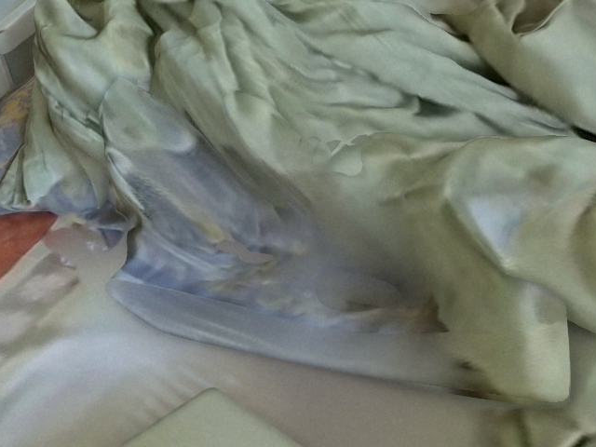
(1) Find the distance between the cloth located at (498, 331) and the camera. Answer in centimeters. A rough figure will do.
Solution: 63 cm
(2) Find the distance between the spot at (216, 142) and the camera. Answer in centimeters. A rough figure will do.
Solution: 78 cm
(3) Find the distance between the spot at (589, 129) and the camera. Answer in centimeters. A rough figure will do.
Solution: 73 cm
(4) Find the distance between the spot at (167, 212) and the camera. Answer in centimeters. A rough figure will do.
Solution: 83 cm
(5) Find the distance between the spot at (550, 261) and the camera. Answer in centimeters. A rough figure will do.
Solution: 60 cm
